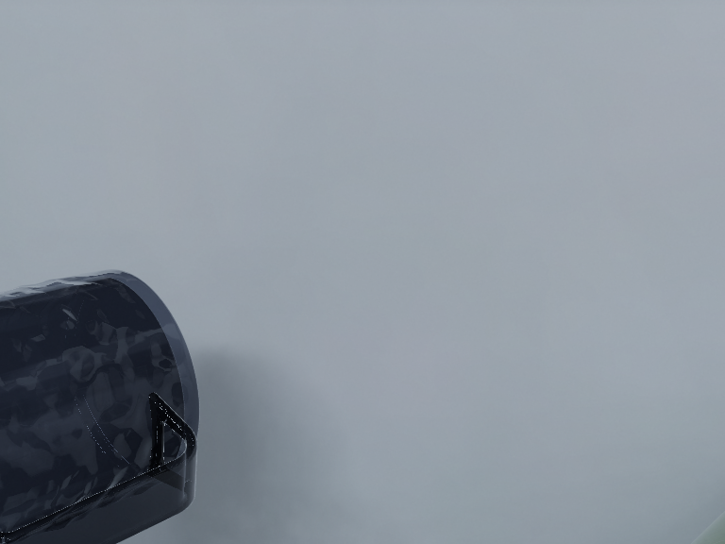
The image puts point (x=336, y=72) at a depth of 39.1 cm.
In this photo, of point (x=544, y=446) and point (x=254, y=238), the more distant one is point (x=254, y=238).
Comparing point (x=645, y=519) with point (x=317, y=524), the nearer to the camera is point (x=645, y=519).
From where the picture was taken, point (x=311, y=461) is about 40.9 cm away.
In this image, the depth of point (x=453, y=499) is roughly 37.8 cm.
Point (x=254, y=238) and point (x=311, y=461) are 8.4 cm apart.
